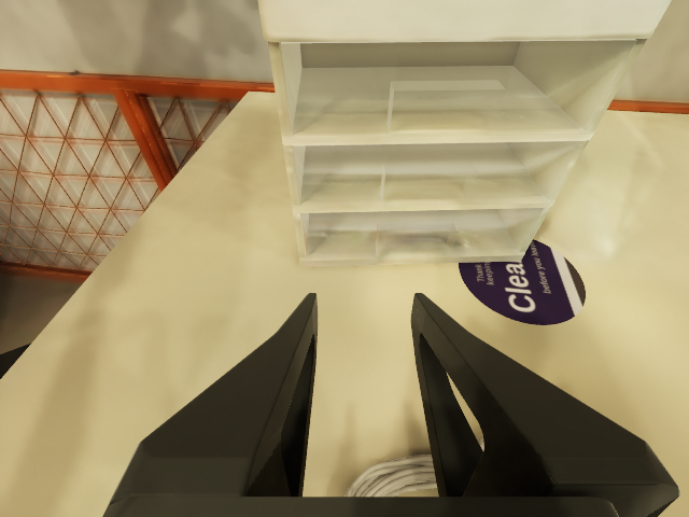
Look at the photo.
camera-to-surface at (406, 194) minus camera-to-surface at (297, 386)? Roughly is fine.
Answer:
8 inches
the depth at the surface at (505, 375)? Roughly is fine.
Answer:
3 inches
please estimate depth for the surface at (443, 261)
Roughly is fine.
Answer:
13 inches
Distance from camera: which is greater, the surface at (421, 377) or the surface at (497, 23)?
Answer:
The surface at (497, 23)
Determine whether the surface at (257, 438) is located at a distance greater than 3.6 inches from the camera.
Answer:
No
So how far is the surface at (497, 23) from the surface at (406, 194)? Roughly is fine.
Answer:
5 inches
